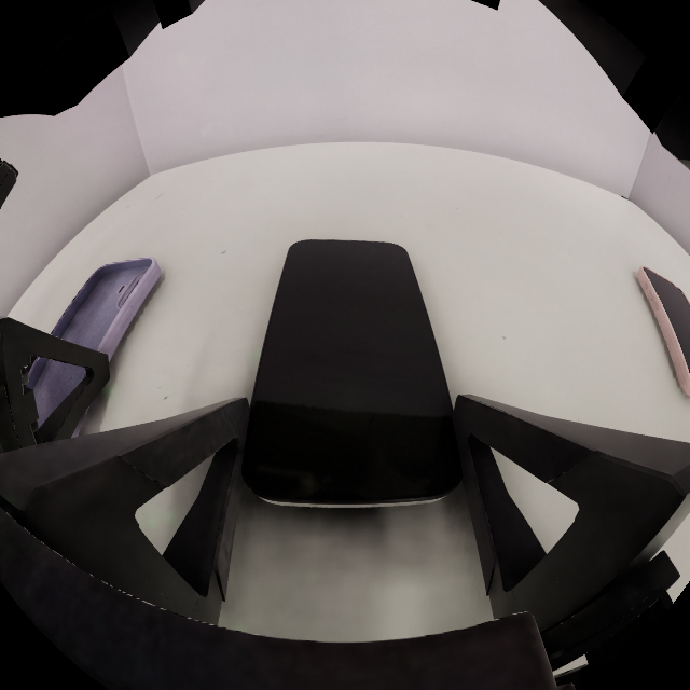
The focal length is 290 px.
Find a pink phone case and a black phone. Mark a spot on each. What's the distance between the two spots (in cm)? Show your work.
Pink phone case: at (649, 293), depth ≈ 14.7 cm
Black phone: at (367, 404), depth ≈ 9.6 cm
Gap across the image ≈ 26.6 cm
Depth gap = 14.7 − 9.6 = 5.1 cm
Straight-line distance = √(gap across the image² + depth gap²) = √(26.6² + 5.1²) = 27.1 cm
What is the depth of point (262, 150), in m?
0.416
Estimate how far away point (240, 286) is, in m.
0.163
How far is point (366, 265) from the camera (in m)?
0.151
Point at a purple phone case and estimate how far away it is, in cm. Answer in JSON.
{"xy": [105, 308], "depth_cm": 15.0}
